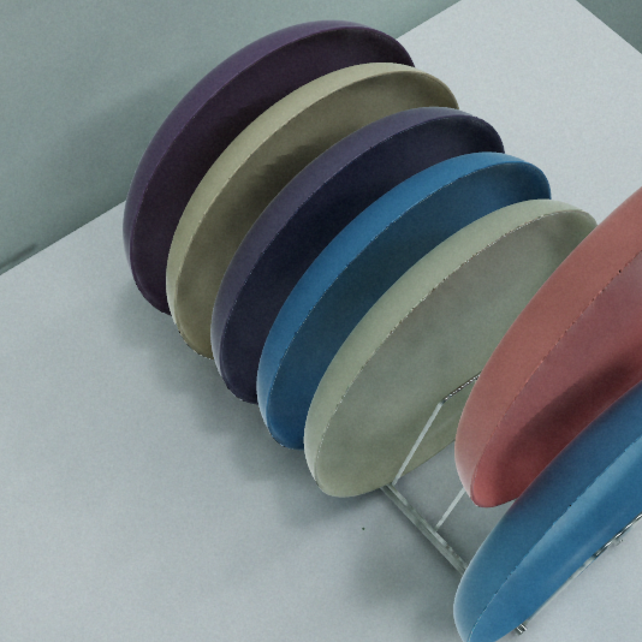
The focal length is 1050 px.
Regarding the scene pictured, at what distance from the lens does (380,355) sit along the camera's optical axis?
20.26 inches

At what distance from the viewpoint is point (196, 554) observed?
1.888ft

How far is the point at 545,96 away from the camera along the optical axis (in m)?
0.784

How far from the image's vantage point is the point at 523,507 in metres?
0.433

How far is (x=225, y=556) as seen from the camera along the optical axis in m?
0.576

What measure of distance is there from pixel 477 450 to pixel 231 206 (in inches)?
8.62

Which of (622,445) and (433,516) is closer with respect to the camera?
(622,445)

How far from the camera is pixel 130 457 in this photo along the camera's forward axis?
0.601 metres

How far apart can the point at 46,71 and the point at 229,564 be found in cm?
27.6

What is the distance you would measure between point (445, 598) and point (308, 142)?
25.9 centimetres

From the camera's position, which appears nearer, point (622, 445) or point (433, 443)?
point (622, 445)

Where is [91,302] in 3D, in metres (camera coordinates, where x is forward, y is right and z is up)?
(0.650, -0.137, 0.011)

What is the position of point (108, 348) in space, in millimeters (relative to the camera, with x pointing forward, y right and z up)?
(635, -124, -16)

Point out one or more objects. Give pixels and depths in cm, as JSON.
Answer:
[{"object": "silver wire plate rack", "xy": [421, 523], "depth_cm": 59.2}, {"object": "blue plate", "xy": [535, 557], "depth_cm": 56.7}]

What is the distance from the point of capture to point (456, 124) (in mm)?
549

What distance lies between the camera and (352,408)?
53.8 cm

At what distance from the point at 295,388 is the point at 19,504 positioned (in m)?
0.161
